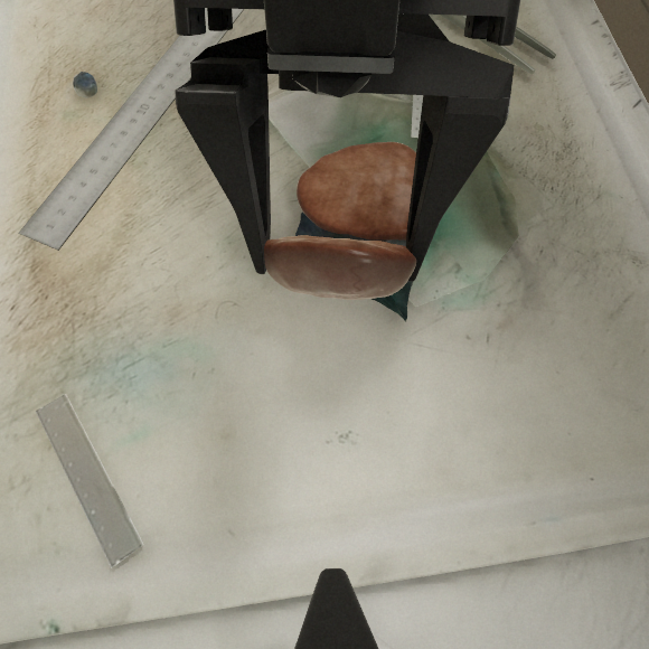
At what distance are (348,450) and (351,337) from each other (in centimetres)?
5.4

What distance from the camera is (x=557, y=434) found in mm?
252

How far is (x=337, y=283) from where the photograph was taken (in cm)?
21.3

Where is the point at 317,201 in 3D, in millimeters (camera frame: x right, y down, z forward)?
(-4, -59, 279)

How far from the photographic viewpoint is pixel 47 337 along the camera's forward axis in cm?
27.3

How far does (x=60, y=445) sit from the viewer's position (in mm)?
249

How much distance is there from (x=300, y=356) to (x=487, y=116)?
13.6 centimetres

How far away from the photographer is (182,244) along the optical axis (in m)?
0.295

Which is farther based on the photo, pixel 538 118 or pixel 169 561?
pixel 538 118

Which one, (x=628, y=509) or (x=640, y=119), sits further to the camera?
(x=640, y=119)

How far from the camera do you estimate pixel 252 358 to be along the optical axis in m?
0.268

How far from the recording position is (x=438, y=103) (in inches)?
7.53

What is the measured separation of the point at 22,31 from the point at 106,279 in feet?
0.652

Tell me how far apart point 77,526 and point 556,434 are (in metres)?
0.207

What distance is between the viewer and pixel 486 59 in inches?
6.72

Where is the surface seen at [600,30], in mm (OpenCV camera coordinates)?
(173, -184, 362)

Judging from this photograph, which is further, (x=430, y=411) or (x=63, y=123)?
(x=63, y=123)
